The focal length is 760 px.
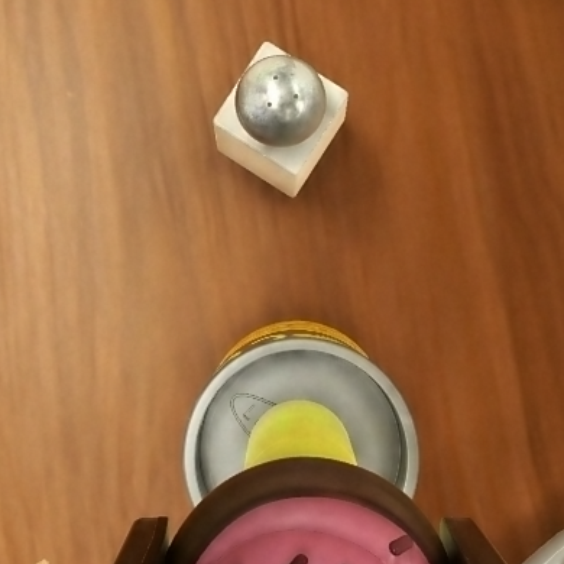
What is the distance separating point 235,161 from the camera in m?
0.272

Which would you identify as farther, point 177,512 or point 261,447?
point 177,512

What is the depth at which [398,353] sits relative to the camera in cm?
27.7

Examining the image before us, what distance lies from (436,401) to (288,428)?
9.9cm

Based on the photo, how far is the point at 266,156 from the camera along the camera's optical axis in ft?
0.712

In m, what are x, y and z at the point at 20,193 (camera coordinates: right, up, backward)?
(-0.095, 0.033, -0.274)

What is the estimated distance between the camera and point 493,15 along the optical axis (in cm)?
27.0

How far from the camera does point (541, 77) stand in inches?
10.67

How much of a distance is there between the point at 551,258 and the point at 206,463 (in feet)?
0.464

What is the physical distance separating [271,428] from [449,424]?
0.099m

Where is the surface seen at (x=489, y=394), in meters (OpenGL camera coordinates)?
(0.074, -0.039, -0.278)

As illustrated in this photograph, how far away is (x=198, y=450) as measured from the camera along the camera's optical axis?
0.751ft

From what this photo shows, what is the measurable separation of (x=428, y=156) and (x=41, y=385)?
162 millimetres

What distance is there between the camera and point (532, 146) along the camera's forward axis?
0.895 feet

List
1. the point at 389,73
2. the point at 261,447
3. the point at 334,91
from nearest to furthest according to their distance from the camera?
the point at 261,447, the point at 334,91, the point at 389,73

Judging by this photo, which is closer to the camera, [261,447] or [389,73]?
[261,447]

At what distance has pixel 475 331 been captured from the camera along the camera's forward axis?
0.908 ft
